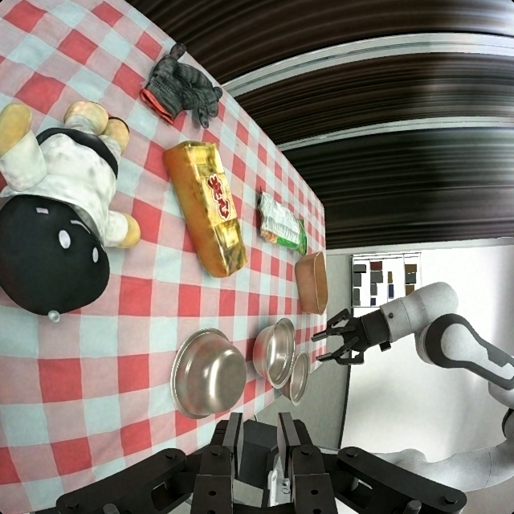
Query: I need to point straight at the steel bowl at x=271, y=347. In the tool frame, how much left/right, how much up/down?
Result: 2.8 centimetres right and 4.2 centimetres down
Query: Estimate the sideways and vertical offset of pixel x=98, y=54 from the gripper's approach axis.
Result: 17.7 centimetres left and 32.5 centimetres up
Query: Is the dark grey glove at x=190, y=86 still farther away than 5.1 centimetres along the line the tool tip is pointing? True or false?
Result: True
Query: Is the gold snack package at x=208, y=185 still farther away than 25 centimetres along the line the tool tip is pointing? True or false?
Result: False
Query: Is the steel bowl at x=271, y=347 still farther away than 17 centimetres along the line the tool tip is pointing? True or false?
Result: True
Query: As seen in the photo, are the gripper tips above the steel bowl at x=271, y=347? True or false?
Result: False
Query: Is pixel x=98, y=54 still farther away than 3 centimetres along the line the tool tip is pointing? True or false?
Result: False
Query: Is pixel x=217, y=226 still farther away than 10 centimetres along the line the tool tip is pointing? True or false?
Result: True
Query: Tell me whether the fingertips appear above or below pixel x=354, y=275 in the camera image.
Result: Below
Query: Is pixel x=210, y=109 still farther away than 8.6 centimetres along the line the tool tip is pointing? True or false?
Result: True
